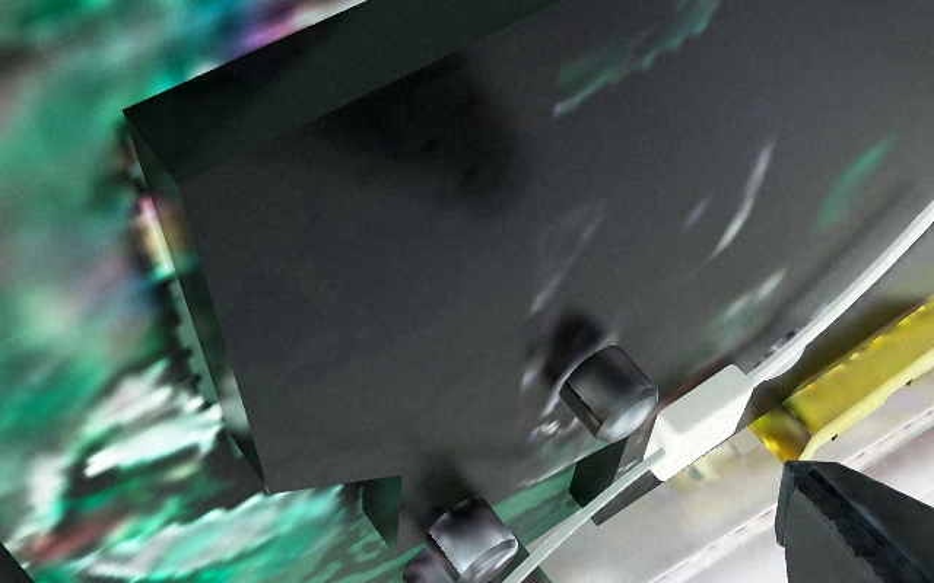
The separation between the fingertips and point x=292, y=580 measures 2.0 cm.
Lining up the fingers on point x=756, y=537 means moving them 4.0 cm to the right and 4.5 cm down.
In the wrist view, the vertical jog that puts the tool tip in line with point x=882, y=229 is 0.3 cm up.
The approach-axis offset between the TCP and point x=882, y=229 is 3.4 cm.
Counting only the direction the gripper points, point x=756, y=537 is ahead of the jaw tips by 4.4 cm.
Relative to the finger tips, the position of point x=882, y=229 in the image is higher.
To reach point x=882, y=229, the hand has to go right.
